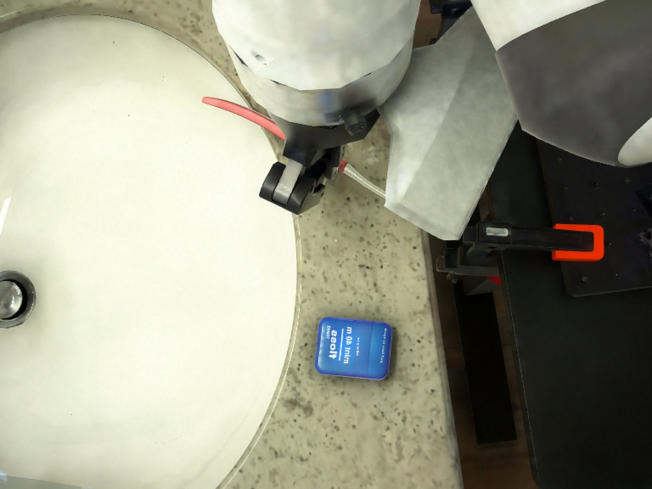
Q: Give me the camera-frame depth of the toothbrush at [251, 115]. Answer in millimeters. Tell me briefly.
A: Somewhere near 537 millimetres.
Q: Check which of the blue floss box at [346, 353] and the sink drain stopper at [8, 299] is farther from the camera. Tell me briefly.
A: The sink drain stopper is deeper.
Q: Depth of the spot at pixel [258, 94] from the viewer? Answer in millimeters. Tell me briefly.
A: 326 millimetres from the camera.
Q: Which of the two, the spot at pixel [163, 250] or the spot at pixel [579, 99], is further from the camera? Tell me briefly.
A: The spot at pixel [163, 250] sits farther back.
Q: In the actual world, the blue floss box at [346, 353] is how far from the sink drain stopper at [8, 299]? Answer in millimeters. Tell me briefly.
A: About 361 millimetres, straight-line.
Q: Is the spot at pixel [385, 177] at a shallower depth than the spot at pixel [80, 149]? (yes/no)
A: yes
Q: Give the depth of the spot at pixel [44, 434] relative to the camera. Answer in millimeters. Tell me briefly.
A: 634 millimetres.
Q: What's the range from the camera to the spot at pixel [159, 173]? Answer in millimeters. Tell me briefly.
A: The spot at pixel [159, 173] sits about 669 millimetres away.
